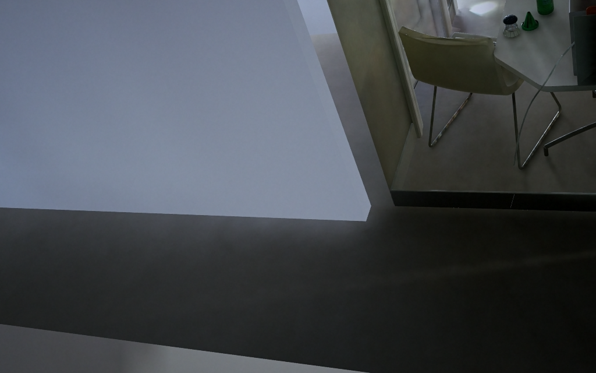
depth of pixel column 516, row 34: 10.1ft
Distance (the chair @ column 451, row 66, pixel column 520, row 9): 1.3ft
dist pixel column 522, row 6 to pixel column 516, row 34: 0.7ft
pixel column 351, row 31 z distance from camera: 10.0ft
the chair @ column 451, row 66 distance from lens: 10.5ft
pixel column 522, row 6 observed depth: 10.5ft
